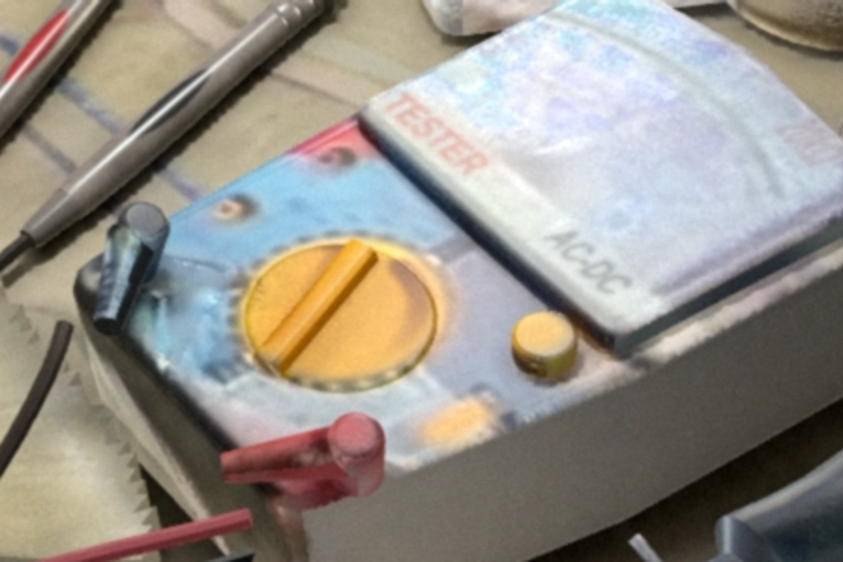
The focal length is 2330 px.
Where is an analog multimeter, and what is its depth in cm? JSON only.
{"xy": [379, 429], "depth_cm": 43.9}
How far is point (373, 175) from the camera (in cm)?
50.3
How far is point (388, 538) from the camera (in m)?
0.465
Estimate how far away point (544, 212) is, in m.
0.484
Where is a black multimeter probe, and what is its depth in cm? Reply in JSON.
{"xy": [285, 15], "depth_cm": 59.0}
